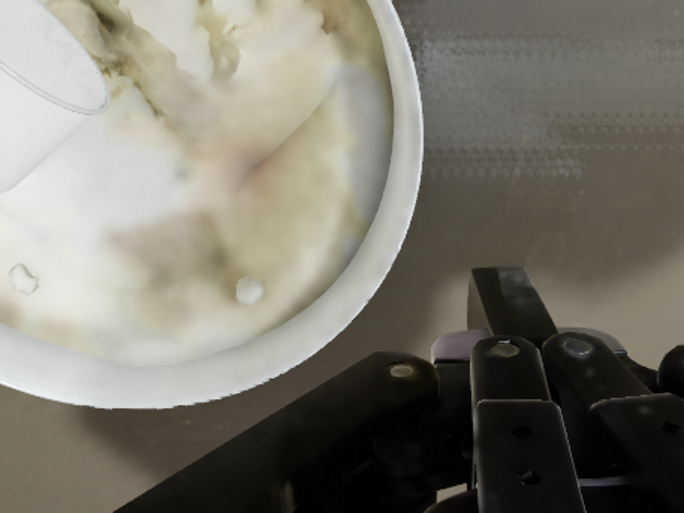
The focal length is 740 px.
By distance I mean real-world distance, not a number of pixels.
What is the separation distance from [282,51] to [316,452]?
0.444ft

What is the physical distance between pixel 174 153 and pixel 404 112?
8.1 cm

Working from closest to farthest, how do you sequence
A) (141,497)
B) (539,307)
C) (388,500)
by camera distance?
(141,497) < (388,500) < (539,307)

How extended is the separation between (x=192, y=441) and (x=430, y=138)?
165 mm

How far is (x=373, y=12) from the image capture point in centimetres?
20.8

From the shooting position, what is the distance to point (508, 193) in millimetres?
293

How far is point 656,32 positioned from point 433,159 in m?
0.096

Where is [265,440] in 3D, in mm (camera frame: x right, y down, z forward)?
(-11, 26, 103)

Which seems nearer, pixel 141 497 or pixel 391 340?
pixel 141 497

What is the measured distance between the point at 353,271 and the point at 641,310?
154mm

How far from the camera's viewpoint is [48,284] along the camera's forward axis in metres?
0.240

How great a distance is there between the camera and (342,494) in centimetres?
10.8

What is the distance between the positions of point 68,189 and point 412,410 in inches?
6.09

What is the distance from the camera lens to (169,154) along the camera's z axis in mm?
247

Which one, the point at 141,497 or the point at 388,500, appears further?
the point at 388,500

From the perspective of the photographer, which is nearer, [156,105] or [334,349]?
[156,105]

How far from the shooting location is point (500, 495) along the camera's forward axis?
83 mm

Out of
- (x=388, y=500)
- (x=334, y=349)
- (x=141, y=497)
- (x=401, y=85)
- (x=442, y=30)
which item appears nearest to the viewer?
(x=141, y=497)

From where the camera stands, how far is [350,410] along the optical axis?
109 millimetres

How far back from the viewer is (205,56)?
0.202m

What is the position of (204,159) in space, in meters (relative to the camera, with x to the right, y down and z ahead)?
(-0.046, -0.032, 0.250)

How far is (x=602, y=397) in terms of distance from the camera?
0.109m

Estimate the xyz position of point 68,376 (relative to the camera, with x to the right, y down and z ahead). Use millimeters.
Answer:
(-86, 38, 235)
